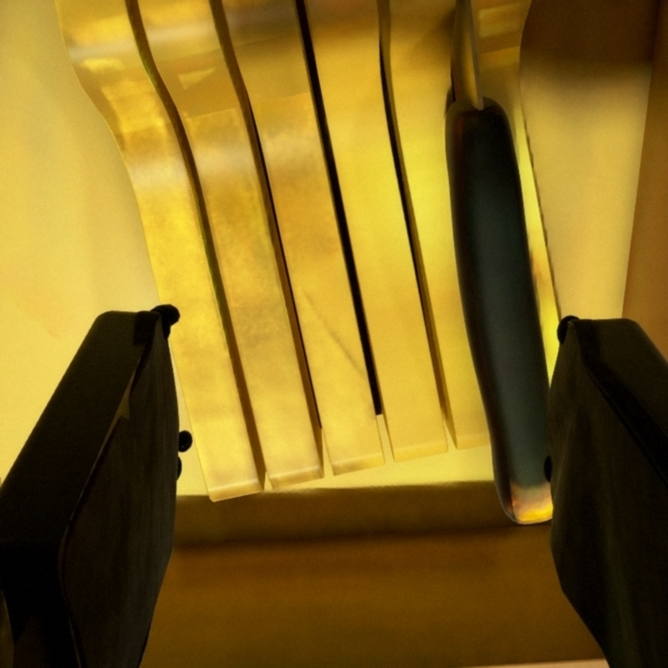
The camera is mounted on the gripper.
Question: Say how far point (459,154) is from point (525,559). (in centimeters) Roughly is fine.
Answer: 18 centimeters

Question: In this photo, does point (525,559) lie less than 69 centimeters from the point the shot was taken from? Answer yes or no.
Answer: yes

Question: What's the camera's distance to point (222,317) in centimeters? Roughly is fine.
Answer: 28 centimeters

Question: Could you estimate how far point (459,154) is from the camera in centimeters? Roughly is fine.
Answer: 23 centimeters

Question: I want to know how far point (441,127) is from the camera. (in centimeters) Roughly is fine.
Answer: 27 centimeters

